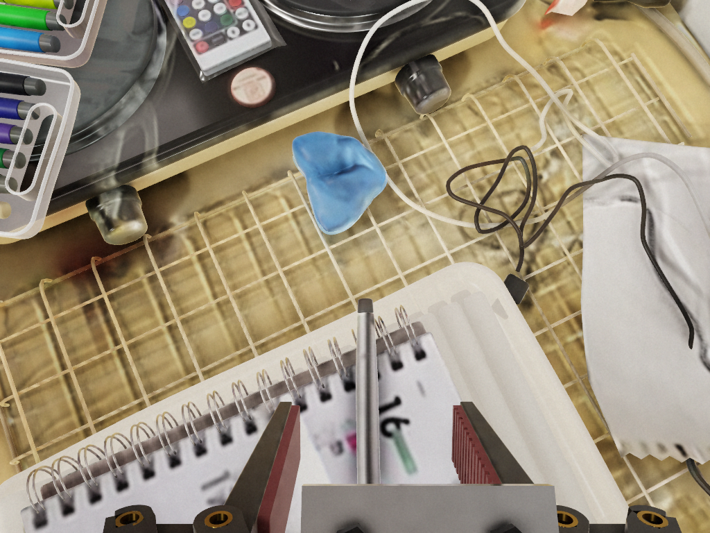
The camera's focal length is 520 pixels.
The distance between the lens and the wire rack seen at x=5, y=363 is 12.7 inches.
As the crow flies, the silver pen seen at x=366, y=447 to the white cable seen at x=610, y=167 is 8.9 inches.
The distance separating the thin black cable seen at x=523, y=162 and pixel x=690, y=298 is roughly 5.3 inches.
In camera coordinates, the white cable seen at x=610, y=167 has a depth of 12.7 inches.
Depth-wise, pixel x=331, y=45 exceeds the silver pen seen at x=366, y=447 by 4.1 inches.
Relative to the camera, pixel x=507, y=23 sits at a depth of 15.9 inches.
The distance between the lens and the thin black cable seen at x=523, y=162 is 13.6 inches.
